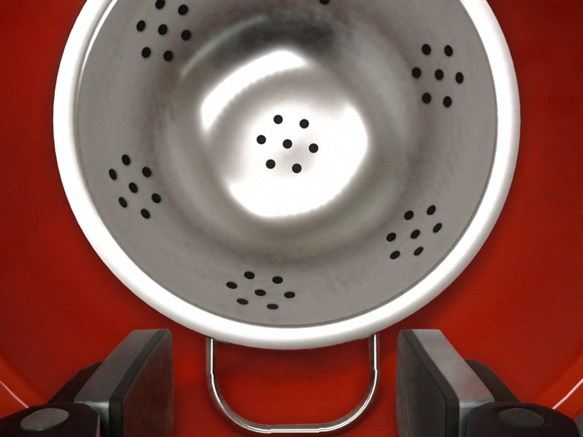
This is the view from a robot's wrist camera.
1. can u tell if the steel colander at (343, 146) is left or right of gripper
Right
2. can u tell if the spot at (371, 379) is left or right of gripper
Right
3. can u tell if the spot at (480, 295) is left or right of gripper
Right
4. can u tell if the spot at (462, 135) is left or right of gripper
Right
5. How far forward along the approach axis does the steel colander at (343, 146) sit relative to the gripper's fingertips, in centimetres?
Approximately 5.4 cm
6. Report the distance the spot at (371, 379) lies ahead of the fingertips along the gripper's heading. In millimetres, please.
Approximately 13 mm
